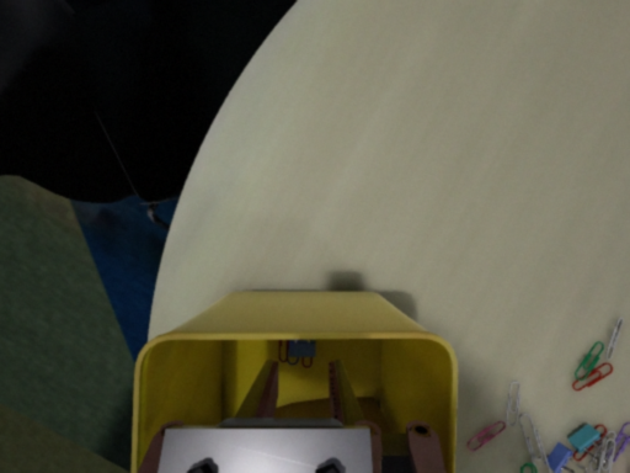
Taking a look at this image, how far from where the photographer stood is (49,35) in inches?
17.67

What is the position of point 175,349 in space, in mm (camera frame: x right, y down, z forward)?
(-70, 56, 141)

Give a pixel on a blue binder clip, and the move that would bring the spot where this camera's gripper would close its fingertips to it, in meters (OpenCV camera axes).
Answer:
(554,463), offset (0.183, 0.088, 0.051)

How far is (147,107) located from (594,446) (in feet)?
2.297

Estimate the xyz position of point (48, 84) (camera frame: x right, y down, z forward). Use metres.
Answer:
(-0.408, -0.233, 0.433)

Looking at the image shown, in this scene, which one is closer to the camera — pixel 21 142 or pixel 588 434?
pixel 588 434

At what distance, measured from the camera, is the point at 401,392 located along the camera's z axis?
0.556 feet

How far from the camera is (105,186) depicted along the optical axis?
0.525 metres

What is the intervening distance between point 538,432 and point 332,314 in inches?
7.86

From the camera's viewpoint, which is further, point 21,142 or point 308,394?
point 21,142

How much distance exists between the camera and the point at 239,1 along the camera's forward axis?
490 millimetres

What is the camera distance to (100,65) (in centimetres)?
50.0

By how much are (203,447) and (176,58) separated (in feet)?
2.025

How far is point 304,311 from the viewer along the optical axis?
6.14 inches

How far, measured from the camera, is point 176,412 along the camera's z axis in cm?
14.4

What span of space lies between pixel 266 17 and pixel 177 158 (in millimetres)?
289

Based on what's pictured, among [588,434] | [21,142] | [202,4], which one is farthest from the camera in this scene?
[202,4]

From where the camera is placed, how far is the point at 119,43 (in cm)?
49.8

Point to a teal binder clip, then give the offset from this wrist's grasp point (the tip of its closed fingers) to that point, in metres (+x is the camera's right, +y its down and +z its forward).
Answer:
[583,435], offset (0.204, 0.066, 0.050)
